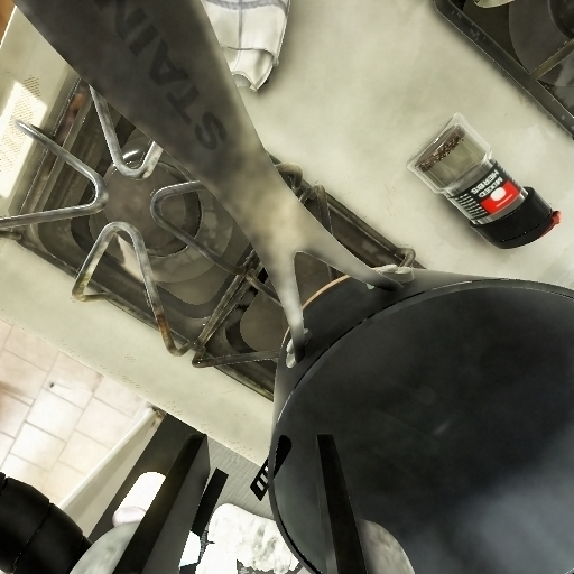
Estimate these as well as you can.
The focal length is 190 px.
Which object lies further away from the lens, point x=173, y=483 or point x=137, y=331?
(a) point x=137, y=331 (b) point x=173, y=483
a
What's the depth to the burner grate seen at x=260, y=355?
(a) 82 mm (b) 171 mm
b
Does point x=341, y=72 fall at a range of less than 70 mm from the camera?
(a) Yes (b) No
b
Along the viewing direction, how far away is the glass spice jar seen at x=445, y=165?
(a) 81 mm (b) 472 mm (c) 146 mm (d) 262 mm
c
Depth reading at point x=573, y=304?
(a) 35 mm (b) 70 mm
b
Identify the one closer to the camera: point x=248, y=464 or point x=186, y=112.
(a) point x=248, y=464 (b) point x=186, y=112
b
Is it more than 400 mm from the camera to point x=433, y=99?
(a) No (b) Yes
a
